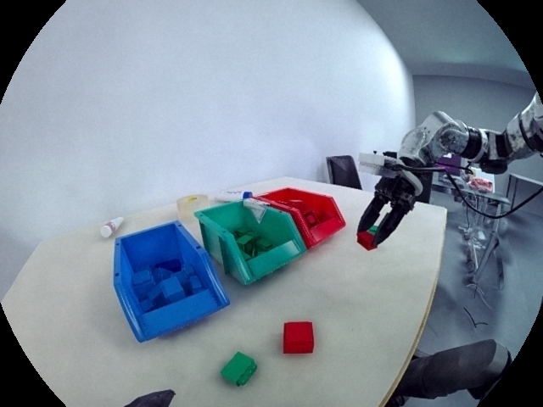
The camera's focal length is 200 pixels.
Query: From the camera, how far is the blue block near (170, 286)?
Result: Estimated at 7.6 inches.
Query: Nearer to camera: the small green block near (237, 365), or the blue bin near (129, 246)?
Result: The small green block, I think.
Query: Where along the depth axis is the green bin near (224, 253), counting from the camera?
Result: Its depth is about 11.5 inches.
Query: Does the camera see the small red block near (366, 239) at a greater distance than the point at (189, 2)?
Result: No.
Query: I'm trying to figure out if the point at (181, 22) or the point at (258, 404) is closer to the camera. Which?
Result: The closer one is the point at (258, 404).
Query: Check: the point at (282, 19) nearer than 71 inches to camera?
Result: Yes.
